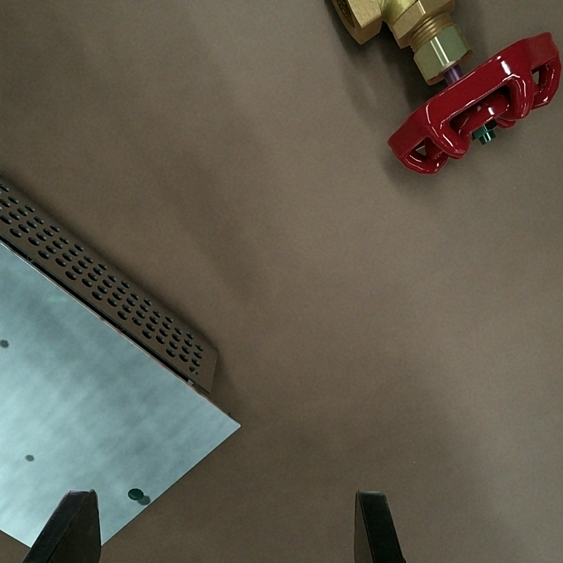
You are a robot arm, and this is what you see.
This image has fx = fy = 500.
Query: Compare the depth of the brass valve seen at column 461, row 102 and the surface at column 211, row 411; which is closer to the camera?
Result: The brass valve seen at column 461, row 102.
Query: Compare the depth of the surface at column 469, row 295 and the surface at column 290, row 103; which is closer to the camera?
Result: The surface at column 290, row 103.
Query: Compare the depth of the surface at column 289, row 388 and the surface at column 401, row 122; which is closer to the camera?
Result: The surface at column 401, row 122.
Query: Compare the depth of the surface at column 9, row 9 and the surface at column 478, row 338; which is closer to the camera?
Result: The surface at column 9, row 9.
